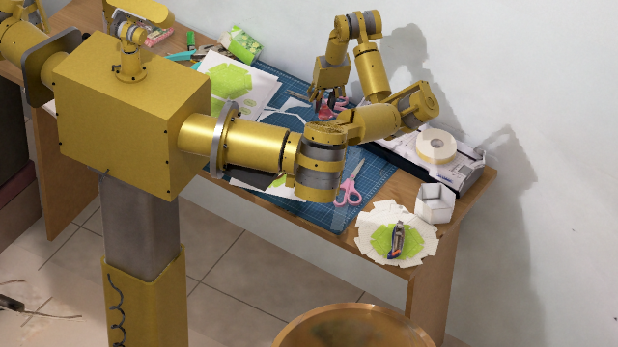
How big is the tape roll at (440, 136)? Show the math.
True span ≈ 10.5 cm
Edge pixels: (416, 146), (456, 146)
Apparent span = 456 - 416 = 40 px
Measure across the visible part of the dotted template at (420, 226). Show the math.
True span ≈ 7.9 cm
Edge pixels: (410, 220), (435, 236)
Apparent span = √((435 - 410)² + (236 - 220)²) = 30 px
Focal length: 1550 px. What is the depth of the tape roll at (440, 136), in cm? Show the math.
Distance from the camera = focal length × true span / apparent span = 1550 × 10.5 / 40 = 406.9 cm
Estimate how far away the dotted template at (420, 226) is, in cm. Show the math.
Distance from the camera = focal length × true span / apparent span = 1550 × 7.9 / 30 = 408.2 cm
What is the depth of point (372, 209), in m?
3.97
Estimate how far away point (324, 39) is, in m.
4.19
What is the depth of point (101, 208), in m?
3.66
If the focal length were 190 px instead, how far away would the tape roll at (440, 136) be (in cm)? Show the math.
Distance from the camera = focal length × true span / apparent span = 190 × 10.5 / 40 = 49.9 cm
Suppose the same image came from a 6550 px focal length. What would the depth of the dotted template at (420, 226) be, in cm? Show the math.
Distance from the camera = focal length × true span / apparent span = 6550 × 7.9 / 30 = 1724.8 cm
